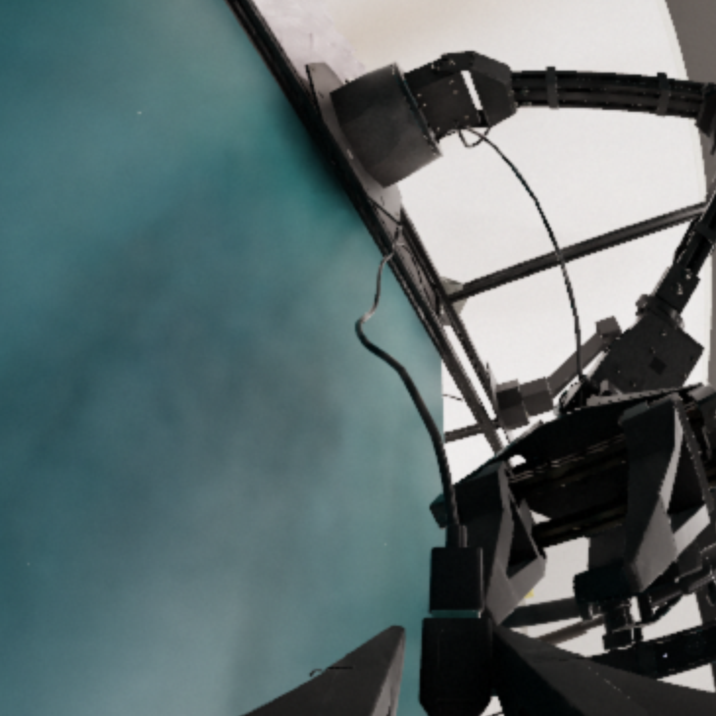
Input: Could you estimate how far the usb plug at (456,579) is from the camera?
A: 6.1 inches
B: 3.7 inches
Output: B
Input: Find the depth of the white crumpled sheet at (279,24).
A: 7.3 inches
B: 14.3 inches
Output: B
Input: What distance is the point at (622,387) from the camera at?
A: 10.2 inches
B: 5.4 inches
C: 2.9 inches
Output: A
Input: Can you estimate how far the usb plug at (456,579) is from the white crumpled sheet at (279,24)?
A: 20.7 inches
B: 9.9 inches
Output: A
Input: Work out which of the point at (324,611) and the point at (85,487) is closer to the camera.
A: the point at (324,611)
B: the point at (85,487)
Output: B
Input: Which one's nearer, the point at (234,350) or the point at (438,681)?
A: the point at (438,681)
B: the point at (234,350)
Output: A
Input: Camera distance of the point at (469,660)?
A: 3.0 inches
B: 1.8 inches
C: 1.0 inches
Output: A
